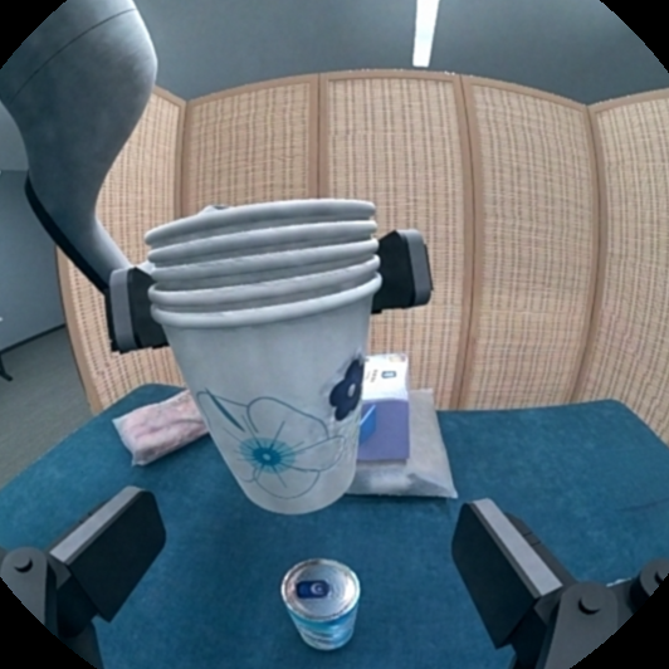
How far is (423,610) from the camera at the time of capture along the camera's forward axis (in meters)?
0.206

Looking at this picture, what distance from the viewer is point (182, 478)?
403 mm

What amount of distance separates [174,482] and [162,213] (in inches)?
32.27

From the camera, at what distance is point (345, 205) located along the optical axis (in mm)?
58

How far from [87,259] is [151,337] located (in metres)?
0.183

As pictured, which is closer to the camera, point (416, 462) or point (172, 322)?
point (172, 322)

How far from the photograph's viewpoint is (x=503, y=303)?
2.692ft

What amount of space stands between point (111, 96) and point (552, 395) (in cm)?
129.7

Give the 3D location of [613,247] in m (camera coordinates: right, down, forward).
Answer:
(0.950, -0.283, 0.621)

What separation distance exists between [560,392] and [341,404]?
3.886ft

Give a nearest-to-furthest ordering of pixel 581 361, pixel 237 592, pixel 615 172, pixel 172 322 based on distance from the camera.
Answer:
pixel 172 322 < pixel 237 592 < pixel 615 172 < pixel 581 361

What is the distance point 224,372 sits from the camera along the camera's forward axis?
6.4cm

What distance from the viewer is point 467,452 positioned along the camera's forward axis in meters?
0.466

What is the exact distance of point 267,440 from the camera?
0.074 m

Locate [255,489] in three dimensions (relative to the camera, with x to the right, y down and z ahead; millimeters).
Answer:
(-27, 55, 89)

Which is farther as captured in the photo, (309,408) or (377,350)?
(377,350)

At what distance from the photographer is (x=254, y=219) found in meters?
0.051
